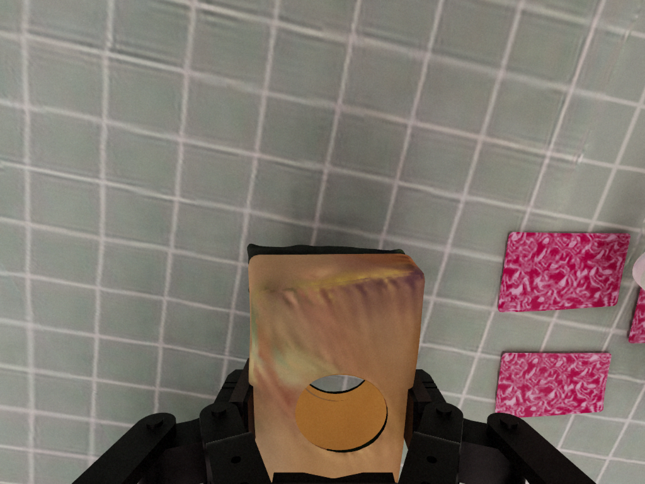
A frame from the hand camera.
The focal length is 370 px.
[request] What is the depth value of the playing card at (537,276)?
(1) 0.130 m
(2) 0.263 m
[reply] 2
[request] Depth ordering question: the spot at pixel (257,334) in front of the spot at pixel (503,374) relative to the camera?
(1) Yes
(2) No
[reply] 1
[request] What is the depth value of the sponge at (303,291)?
(1) 0.031 m
(2) 0.125 m
(3) 0.063 m
(4) 0.016 m
[reply] 2
[request] Please compare the spot at pixel (569,390) and the spot at pixel (427,459) and say which is nearer to the camera.
(1) the spot at pixel (427,459)
(2) the spot at pixel (569,390)
[reply] 1
[request] how far away is the spot at pixel (177,460) from the camera in this shot
(1) 0.051 m
(2) 0.110 m
[reply] 2
[request] The spot at pixel (424,421) — depth?
(1) 0.194 m
(2) 0.114 m
(3) 0.067 m
[reply] 2
[request] Where along the depth axis is the spot at pixel (508,353), counting from the camera?
(1) 0.566 m
(2) 0.280 m
[reply] 2
[request] Say how far the playing card at (537,276) is from the spot at pixel (257,334).
(1) 0.025 m
(2) 0.107 m
(3) 0.221 m
(4) 0.052 m
[reply] 3
